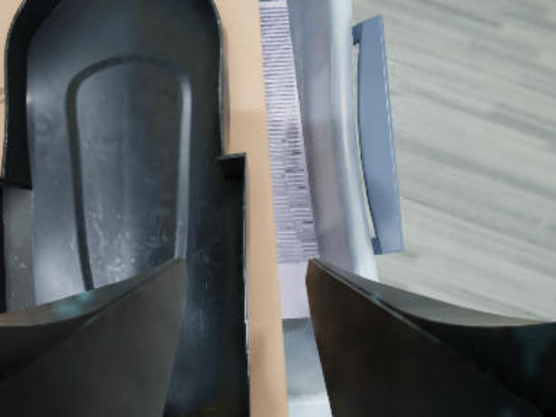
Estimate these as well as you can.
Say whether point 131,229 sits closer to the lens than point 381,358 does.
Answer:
no
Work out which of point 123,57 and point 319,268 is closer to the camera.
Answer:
point 319,268
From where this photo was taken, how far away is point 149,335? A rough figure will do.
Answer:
roughly 8cm
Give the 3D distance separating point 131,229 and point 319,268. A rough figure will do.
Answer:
roughly 15cm
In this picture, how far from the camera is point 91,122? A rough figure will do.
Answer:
roughly 21cm
